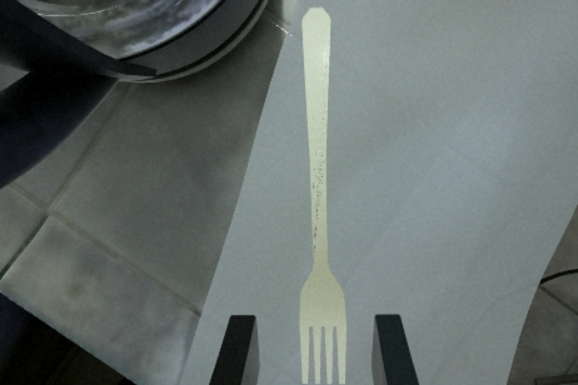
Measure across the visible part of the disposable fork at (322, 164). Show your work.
True size ≈ 16.5 cm
Opposite edges: (322, 9), (322, 326)
Size in pixels = 326 - 9 = 317 px
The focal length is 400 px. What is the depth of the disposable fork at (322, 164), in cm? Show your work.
Distance = focal length * true size / size in pixels = 400 * 16.5 / 317 = 20.8 cm
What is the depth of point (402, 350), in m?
0.10
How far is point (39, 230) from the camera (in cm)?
21.6
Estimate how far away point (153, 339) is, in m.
0.22
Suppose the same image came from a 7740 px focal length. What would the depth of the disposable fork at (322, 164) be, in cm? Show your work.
Distance = focal length * true size / size in pixels = 7740 * 16.5 / 317 = 402.9 cm
